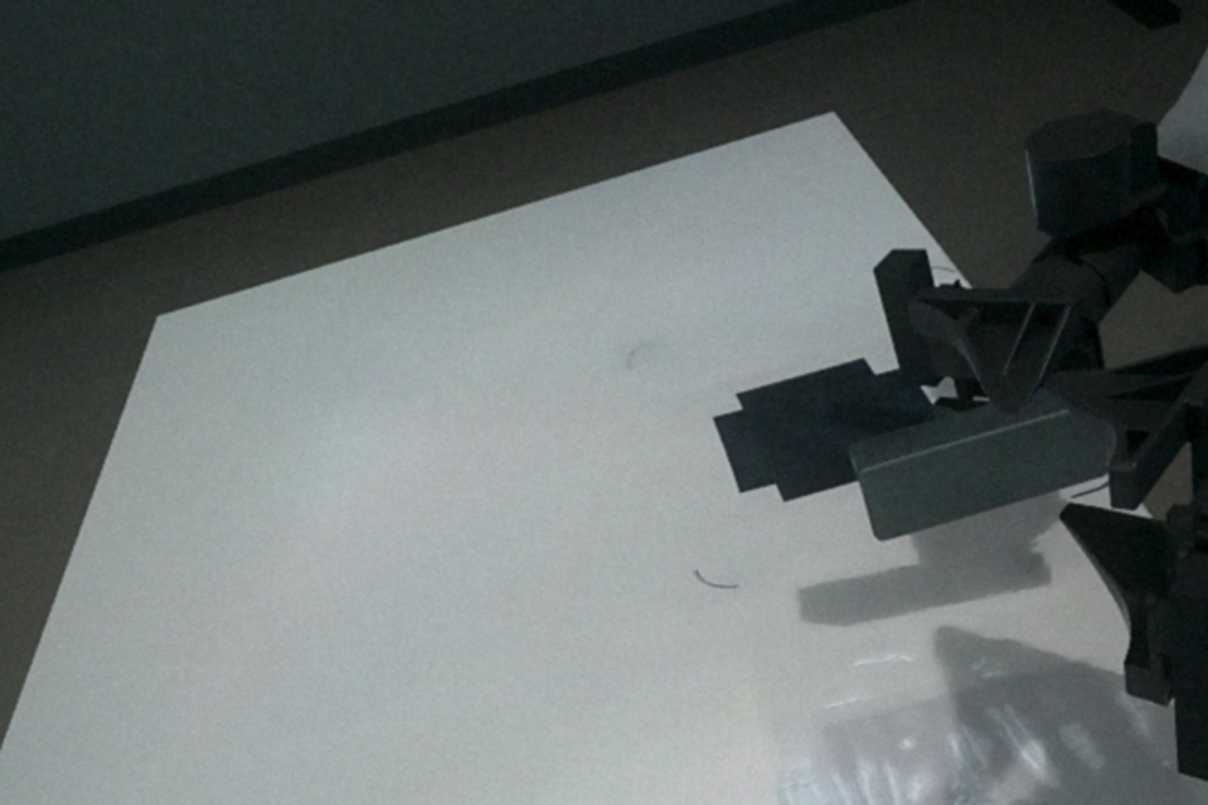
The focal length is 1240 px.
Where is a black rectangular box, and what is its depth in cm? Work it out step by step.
Position in the image: (914, 478)
Edge pixels: (966, 411), (995, 508)
Apparent size = sqrt((995 - 966)^2 + (508 - 411)^2) = 101 px
Physical size ≈ 5.6 cm
Distance from the camera = focal length * physical size / apparent size = 1240 * 5.6 / 101 = 68.8 cm
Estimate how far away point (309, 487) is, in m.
1.04
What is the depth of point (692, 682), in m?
0.75
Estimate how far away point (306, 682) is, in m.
0.85
